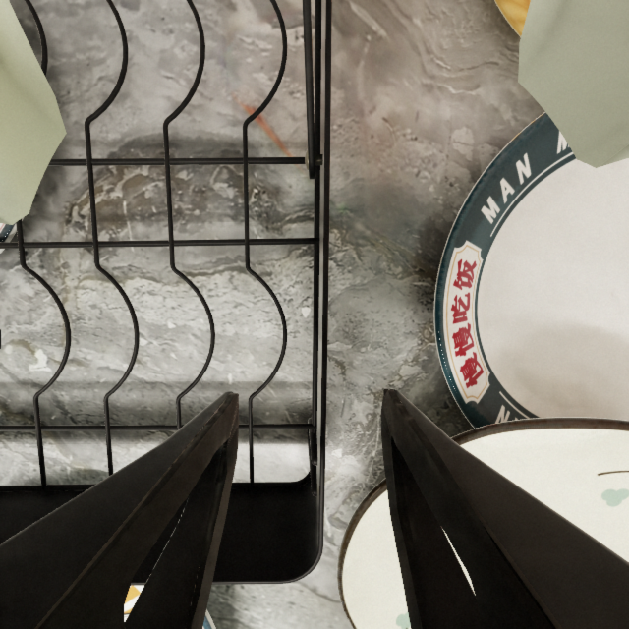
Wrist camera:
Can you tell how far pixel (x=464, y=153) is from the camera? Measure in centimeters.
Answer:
16.1 cm
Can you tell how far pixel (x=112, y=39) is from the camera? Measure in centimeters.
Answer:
15.5 cm
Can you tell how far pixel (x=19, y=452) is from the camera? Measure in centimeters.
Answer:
18.2 cm
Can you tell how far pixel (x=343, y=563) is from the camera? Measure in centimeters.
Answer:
15.3 cm
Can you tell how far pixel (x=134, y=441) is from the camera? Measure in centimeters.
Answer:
18.1 cm
